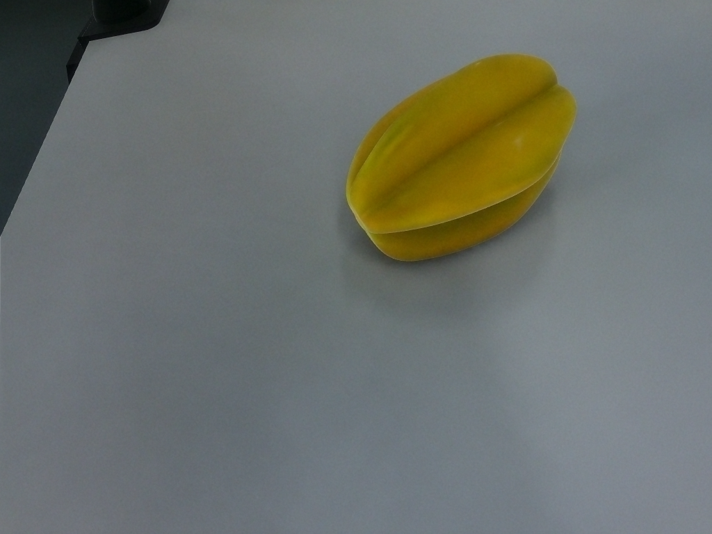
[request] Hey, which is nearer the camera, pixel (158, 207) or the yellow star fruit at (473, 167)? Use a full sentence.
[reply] In this photo, of pixel (158, 207) and the yellow star fruit at (473, 167), the one closer to the camera is the yellow star fruit at (473, 167).
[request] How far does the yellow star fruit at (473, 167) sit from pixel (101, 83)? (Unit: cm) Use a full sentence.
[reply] distance from pixel (101, 83) to the yellow star fruit at (473, 167) is roughly 32.4 centimeters
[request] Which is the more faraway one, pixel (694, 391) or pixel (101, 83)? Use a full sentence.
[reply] Of the pair pixel (694, 391) and pixel (101, 83), the one farther out is pixel (101, 83).
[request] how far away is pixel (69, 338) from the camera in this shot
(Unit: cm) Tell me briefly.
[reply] The camera is separated from pixel (69, 338) by 25.4 centimeters.
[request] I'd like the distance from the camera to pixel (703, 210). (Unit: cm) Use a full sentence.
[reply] Judging by eye, pixel (703, 210) is 24.4 centimeters from the camera.
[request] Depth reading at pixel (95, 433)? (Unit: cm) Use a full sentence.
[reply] From the viewpoint of this photo, pixel (95, 433) is 22.0 centimeters away.
